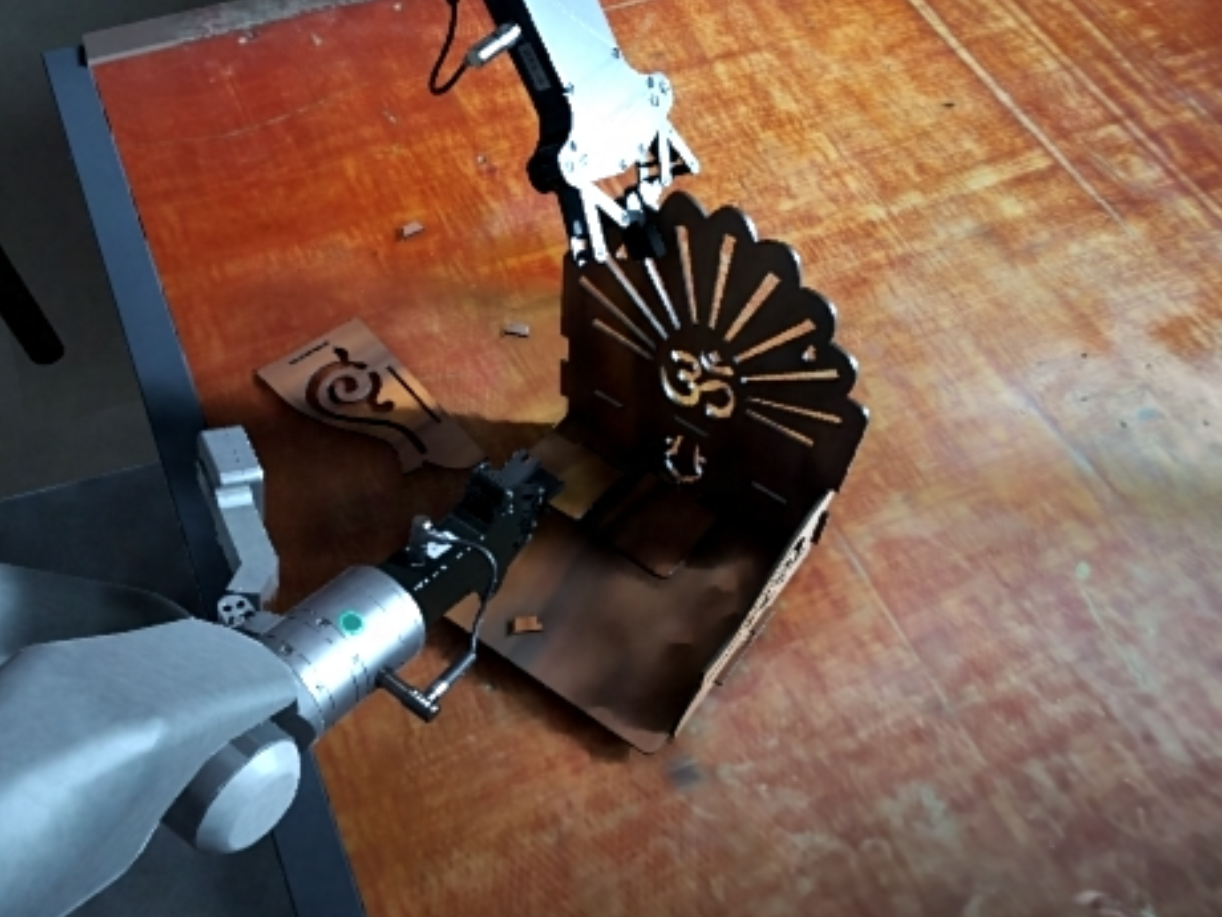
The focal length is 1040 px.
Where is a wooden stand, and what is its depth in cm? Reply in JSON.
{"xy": [612, 663], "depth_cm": 62.0}
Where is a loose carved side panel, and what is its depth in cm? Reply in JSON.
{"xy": [346, 336], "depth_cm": 73.9}
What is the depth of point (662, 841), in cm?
58.4
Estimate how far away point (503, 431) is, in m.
0.711
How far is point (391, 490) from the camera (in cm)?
68.5
